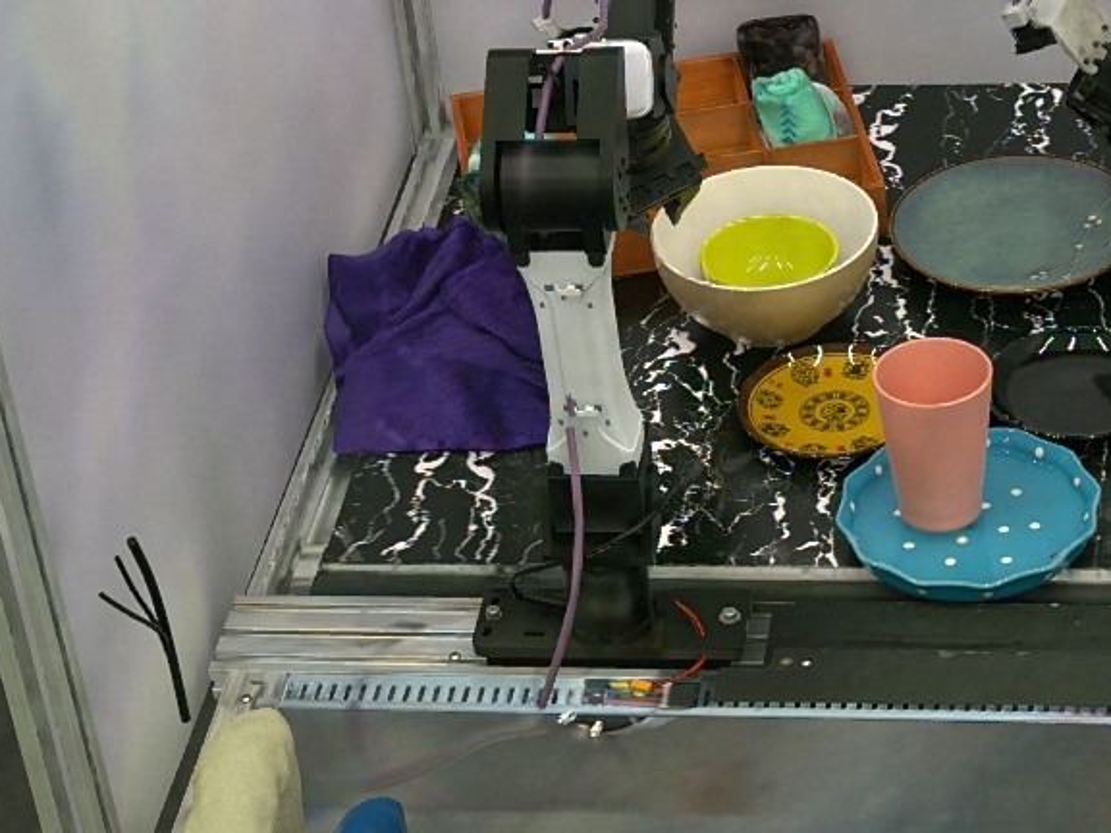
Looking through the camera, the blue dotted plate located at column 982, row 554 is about 2.6 metres away.
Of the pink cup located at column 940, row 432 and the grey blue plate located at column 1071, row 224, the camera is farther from the grey blue plate.
